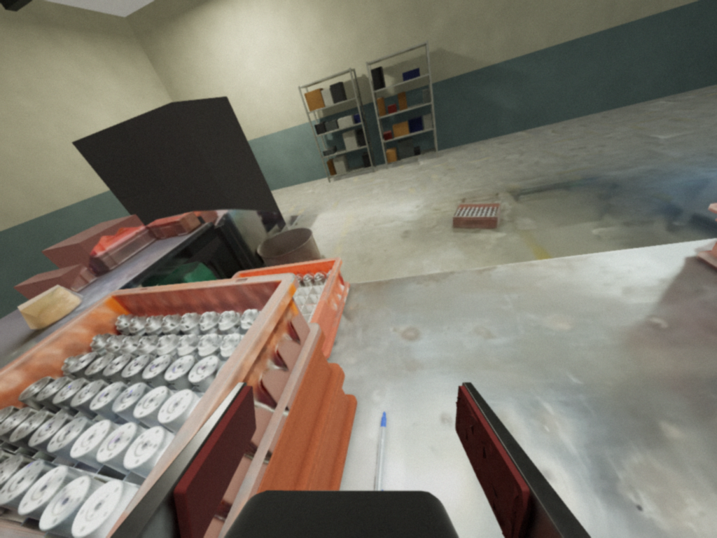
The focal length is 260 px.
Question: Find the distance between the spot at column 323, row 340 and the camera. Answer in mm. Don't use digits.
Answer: four hundred fifty-three millimetres

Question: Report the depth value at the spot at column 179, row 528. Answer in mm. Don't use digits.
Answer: sixty-seven millimetres

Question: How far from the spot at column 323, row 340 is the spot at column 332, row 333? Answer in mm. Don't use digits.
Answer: three hundred twenty millimetres

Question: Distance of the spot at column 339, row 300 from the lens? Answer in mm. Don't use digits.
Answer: eight hundred seventy-one millimetres

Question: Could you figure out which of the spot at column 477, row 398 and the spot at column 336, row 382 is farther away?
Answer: the spot at column 336, row 382

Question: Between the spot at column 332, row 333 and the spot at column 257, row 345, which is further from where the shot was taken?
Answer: the spot at column 332, row 333

